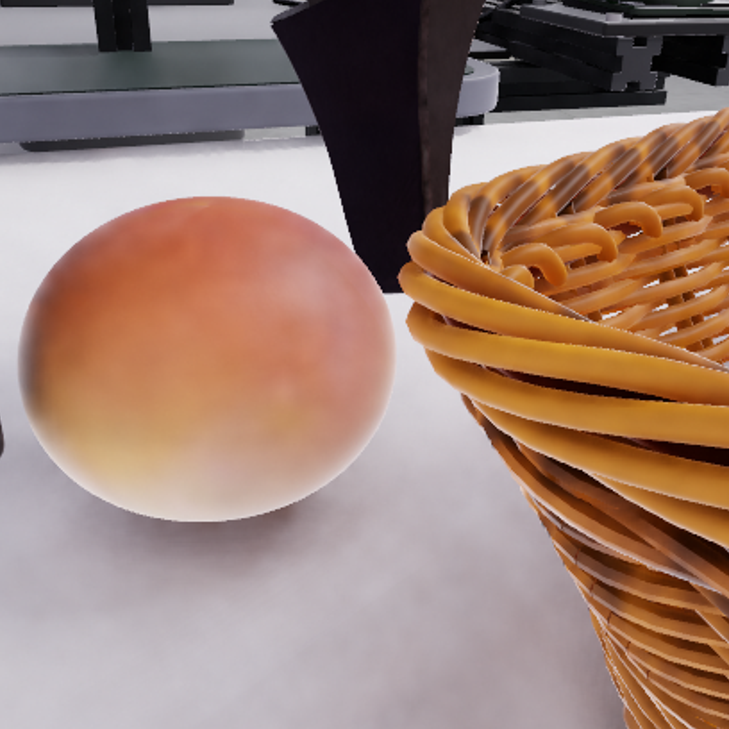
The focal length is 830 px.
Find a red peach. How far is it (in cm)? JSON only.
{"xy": [186, 383], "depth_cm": 12.2}
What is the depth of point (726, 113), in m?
0.148
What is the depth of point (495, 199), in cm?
10.3
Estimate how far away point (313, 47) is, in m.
0.190
